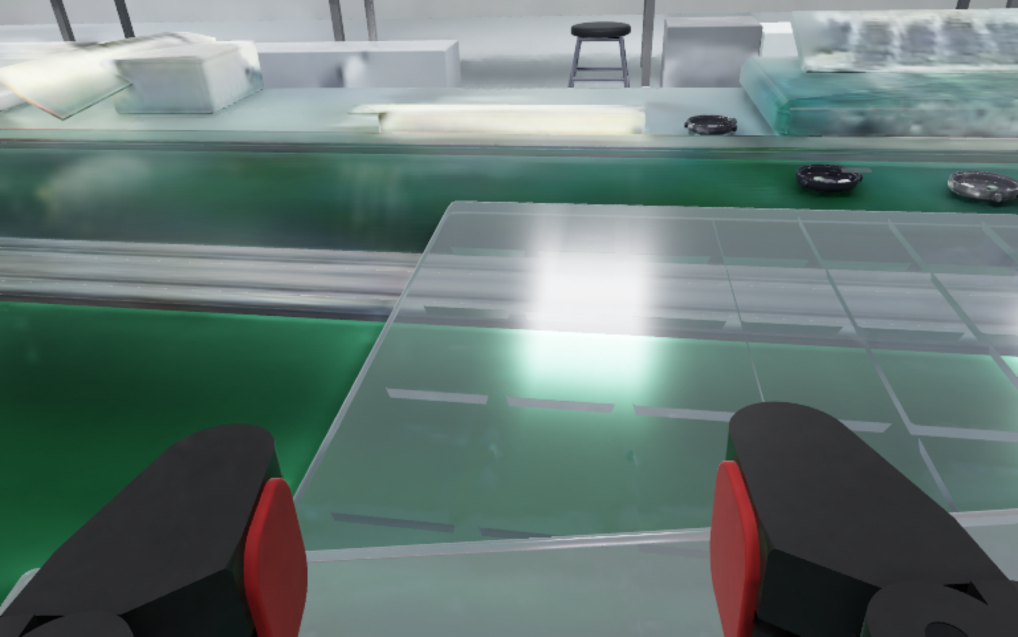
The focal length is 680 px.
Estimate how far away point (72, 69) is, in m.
0.757
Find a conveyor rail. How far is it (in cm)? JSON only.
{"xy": [110, 270], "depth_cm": 42.8}
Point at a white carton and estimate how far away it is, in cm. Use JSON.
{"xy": [184, 68], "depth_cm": 76.9}
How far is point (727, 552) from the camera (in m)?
0.138
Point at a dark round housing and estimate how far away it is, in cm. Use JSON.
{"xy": [806, 175], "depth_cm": 53.7}
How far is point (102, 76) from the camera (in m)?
0.772
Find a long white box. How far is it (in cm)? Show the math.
Location: (607, 124)
Edge pixels: (378, 119), (645, 119)
Apparent span = 645 - 378 = 267 px
Physical span ≈ 26.0 cm
Distance = focal length × physical span / apparent span = 680 × 26.0 / 267 = 66.2 cm
